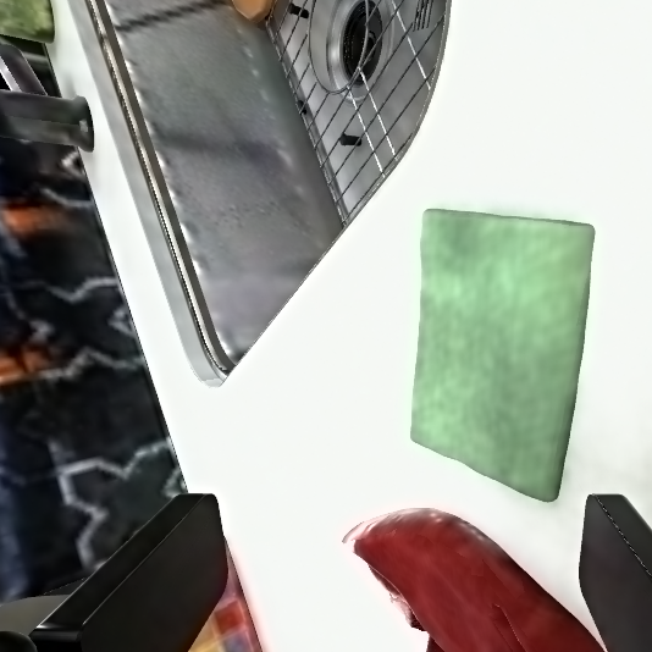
whats closer to the camera the surface at (464, 617) or the sink rack near (348, 138) -> surface at (464, 617)
camera to the green sponge near (493, 292) distance pls
Measure in metres. -> 0.174
hey which is further back, the surface at (160, 644) or the surface at (452, 352) -> surface at (452, 352)
Could you work out the distance between the surface at (471, 633) and the green sponge near (493, 292)? Measure in metres. -> 0.147
I want to know how far the surface at (592, 575) is from the camera. Measure in metres. -> 0.076
Say whether the surface at (626, 615) is located less than 0.04 m from the camera that shot this. -> no
Next, the distance between the surface at (626, 615) and the surface at (160, 644). Measure in metres. -> 0.072
how far away is the surface at (471, 633) from the camera in this shot
Measure in metres. -> 0.187
